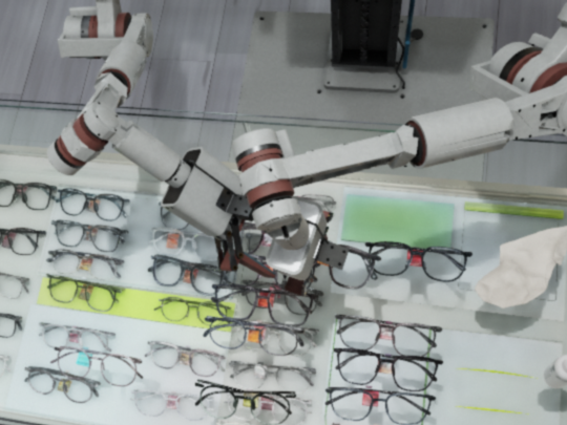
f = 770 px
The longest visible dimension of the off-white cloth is 0.13m.
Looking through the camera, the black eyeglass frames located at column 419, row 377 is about 1.05m away.
